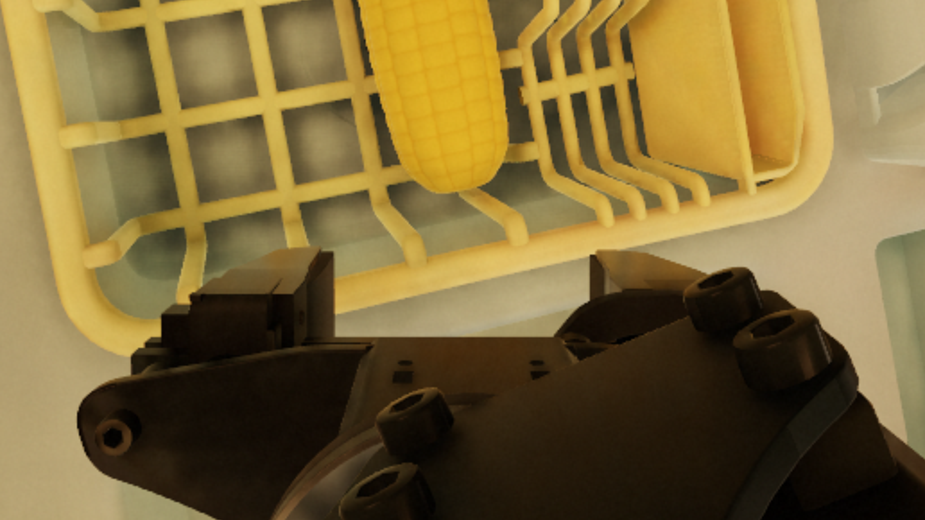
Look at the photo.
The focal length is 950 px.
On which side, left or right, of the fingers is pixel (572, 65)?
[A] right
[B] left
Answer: [A]
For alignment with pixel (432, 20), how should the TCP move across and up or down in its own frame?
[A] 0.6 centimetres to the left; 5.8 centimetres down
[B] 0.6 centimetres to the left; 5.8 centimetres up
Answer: [B]
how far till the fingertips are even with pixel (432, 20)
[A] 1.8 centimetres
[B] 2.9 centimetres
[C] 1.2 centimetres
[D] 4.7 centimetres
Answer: [D]
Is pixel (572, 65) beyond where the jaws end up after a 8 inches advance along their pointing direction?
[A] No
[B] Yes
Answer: [A]
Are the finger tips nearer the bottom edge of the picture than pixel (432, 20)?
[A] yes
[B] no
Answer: [A]
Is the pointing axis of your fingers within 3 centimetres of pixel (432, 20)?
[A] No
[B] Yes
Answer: [A]
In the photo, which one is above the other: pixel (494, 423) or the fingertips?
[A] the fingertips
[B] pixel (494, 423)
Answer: [A]
